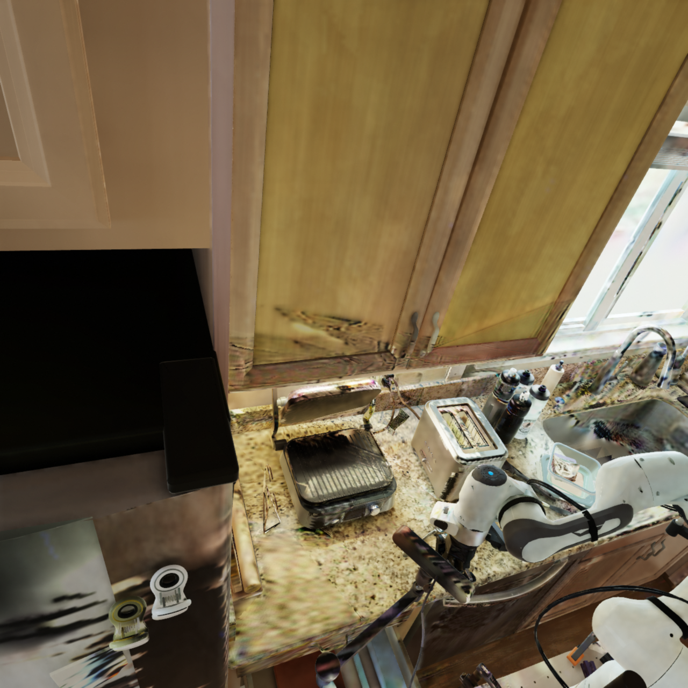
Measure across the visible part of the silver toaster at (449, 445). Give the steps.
True size ~ 24.9 cm
Endpoints: (422, 464), (487, 420)
Apparent size = sqrt((487 - 422)**2 + (464 - 420)**2) = 78 px
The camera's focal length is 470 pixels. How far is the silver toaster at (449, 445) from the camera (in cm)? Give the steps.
Distance from the camera = focal length * true size / apparent size = 470 * 24.9 / 78 = 150.0 cm
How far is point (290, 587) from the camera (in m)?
1.161
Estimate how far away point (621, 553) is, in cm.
168.7
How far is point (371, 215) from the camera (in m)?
0.828
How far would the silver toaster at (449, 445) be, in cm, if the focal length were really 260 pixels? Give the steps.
Distance from the camera = focal length * true size / apparent size = 260 * 24.9 / 78 = 83.0 cm
